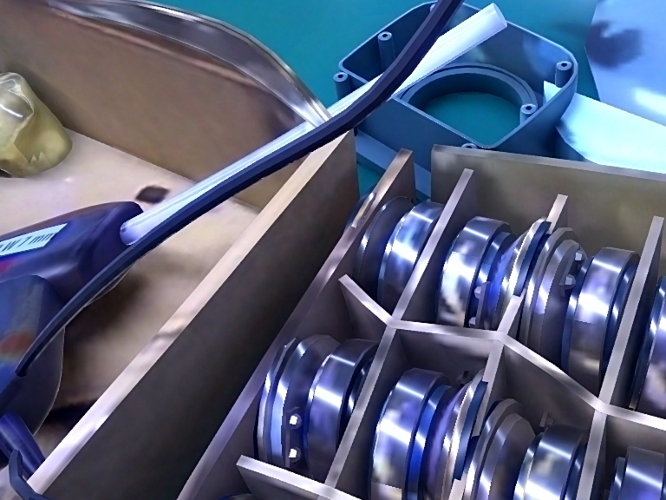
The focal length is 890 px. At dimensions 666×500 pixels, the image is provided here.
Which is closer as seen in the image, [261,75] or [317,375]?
[317,375]

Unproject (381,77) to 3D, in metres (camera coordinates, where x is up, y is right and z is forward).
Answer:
(0.026, 0.007, 0.134)

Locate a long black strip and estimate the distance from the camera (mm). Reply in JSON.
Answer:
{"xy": [161, 234], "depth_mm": 166}

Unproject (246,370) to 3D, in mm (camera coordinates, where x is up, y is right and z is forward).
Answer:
(-37, -27, 277)

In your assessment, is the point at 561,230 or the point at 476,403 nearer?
the point at 476,403

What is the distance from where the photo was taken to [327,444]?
9.10 inches

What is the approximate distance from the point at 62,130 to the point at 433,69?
0.622 feet

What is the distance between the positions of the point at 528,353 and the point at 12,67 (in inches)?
10.33

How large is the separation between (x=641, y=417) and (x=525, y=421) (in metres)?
0.031

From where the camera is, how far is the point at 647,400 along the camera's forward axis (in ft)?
0.773

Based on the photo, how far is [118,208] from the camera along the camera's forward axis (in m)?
0.308

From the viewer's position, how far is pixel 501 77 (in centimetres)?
35.9

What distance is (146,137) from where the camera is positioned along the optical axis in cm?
35.9

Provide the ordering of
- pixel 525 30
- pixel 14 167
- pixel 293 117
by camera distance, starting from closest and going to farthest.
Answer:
pixel 293 117 < pixel 525 30 < pixel 14 167

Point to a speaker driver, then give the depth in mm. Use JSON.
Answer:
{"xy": [423, 440], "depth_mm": 225}

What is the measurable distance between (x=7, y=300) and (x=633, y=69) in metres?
0.257

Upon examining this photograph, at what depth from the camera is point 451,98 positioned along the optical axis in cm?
37.4

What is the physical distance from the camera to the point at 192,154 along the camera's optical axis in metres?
0.348

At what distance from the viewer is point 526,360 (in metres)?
0.231
